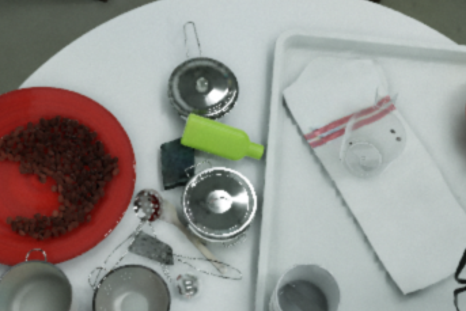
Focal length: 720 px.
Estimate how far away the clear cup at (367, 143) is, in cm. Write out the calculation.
Real span ~ 10.0 cm
Edge pixels: (345, 169), (394, 114)
Span in the image = sqrt((394 - 345)**2 + (169 - 114)**2) = 74 px
Distance from the camera = focal length * real span / span in the image = 720 * 10.0 / 74 = 97.3 cm
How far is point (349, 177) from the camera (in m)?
1.001
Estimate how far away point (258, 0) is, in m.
1.098
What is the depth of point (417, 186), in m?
1.003
